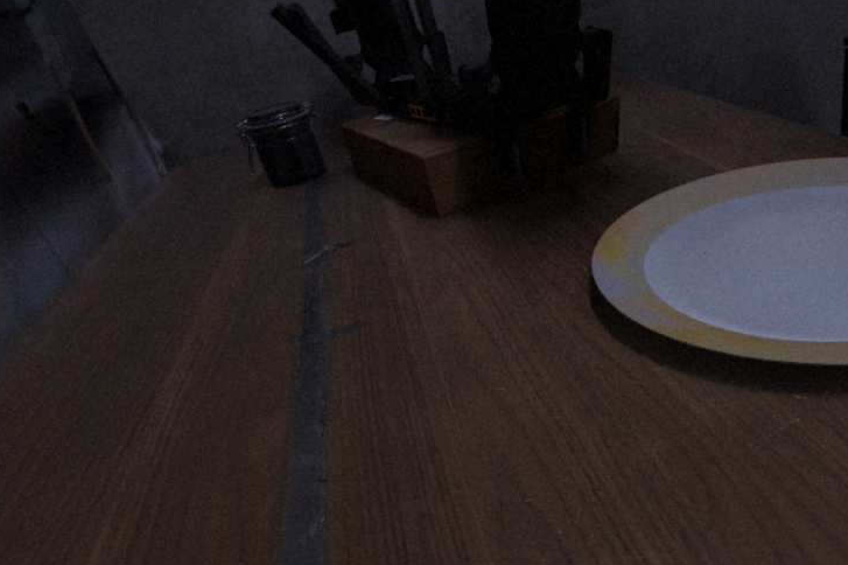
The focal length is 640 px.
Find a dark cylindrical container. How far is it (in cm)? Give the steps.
Pixel: (294, 158)
Opposite edges: (273, 105), (293, 185)
Apparent size = √((293 − 273)² + (185 − 105)²) = 82 px
True size ≈ 10.6 cm
Distance = focal length × true size ÷ apparent size = 640 × 10.6 ÷ 82 = 82.7 cm
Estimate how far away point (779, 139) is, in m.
0.582
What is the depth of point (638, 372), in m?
0.327
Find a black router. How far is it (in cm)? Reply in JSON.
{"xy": [415, 97], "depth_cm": 66.1}
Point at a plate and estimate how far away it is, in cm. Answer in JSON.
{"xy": [665, 269], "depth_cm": 40.9}
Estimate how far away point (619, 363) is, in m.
0.337
